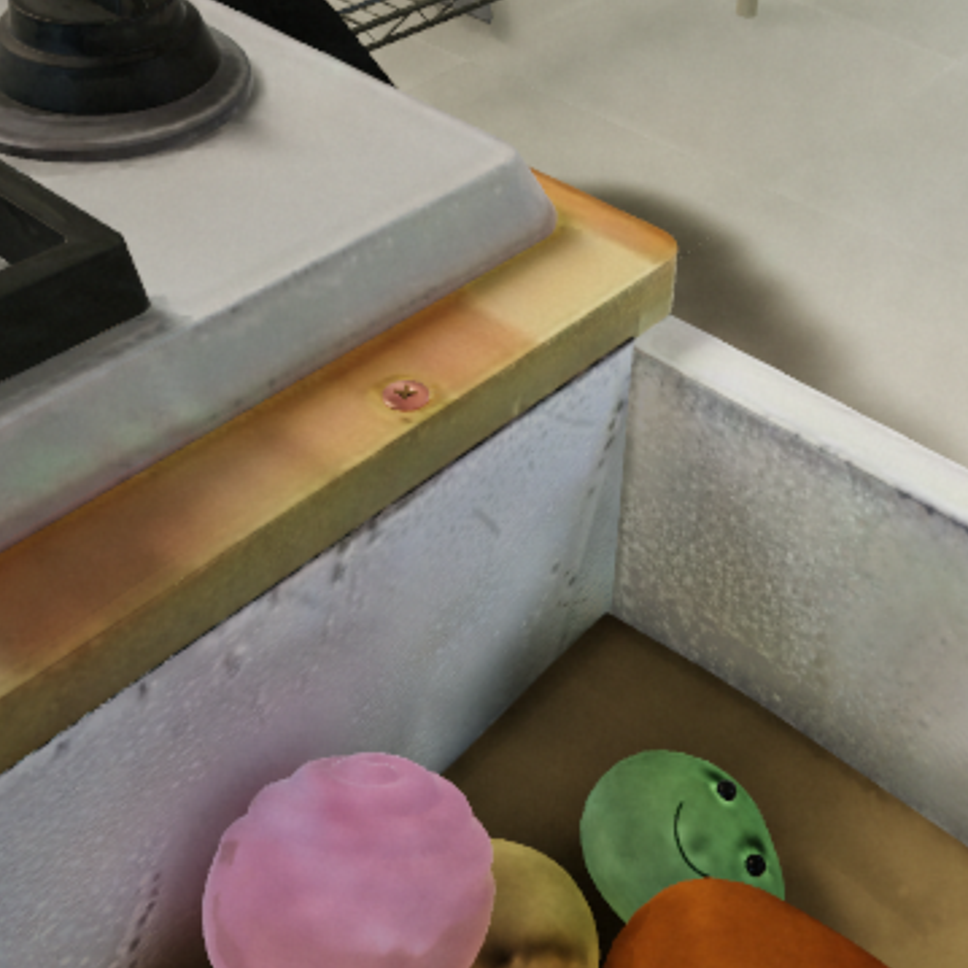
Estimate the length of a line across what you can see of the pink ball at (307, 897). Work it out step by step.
Real span ~ 4.0 cm
Endpoints: (205, 897), (492, 897)
Span in the image = 492 - 205 = 287 px
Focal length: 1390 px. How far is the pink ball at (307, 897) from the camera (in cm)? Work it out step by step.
Distance = focal length * real span / span in the image = 1390 * 4.0 / 287 = 19.4 cm
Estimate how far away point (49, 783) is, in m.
0.173
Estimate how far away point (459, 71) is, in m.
1.503
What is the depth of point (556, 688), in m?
0.271
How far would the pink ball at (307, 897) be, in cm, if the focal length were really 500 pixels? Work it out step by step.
Distance = focal length * real span / span in the image = 500 * 4.0 / 287 = 7.0 cm
